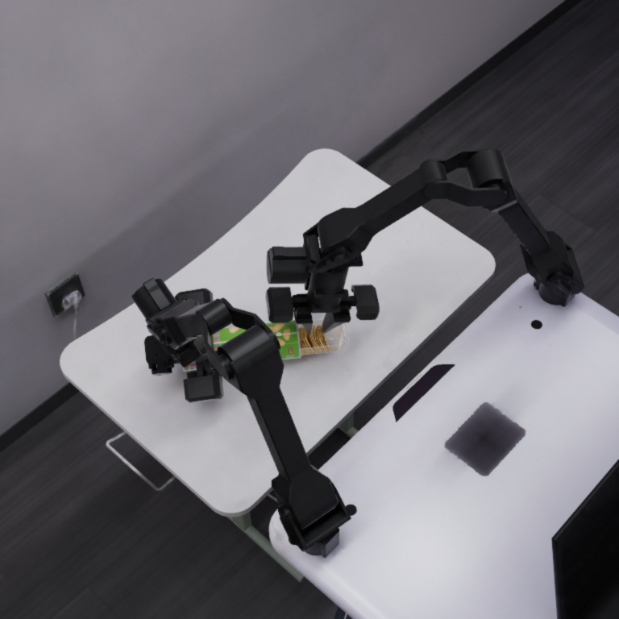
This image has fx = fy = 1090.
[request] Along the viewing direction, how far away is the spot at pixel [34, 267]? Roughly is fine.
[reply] about 227cm
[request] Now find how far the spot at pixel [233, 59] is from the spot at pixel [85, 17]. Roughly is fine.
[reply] about 45cm
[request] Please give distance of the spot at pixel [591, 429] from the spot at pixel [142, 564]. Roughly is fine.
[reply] about 112cm
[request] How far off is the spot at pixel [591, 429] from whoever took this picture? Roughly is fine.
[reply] about 173cm
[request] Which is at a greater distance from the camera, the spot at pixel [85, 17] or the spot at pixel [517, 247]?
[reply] the spot at pixel [517, 247]
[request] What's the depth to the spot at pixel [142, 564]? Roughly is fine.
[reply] about 241cm
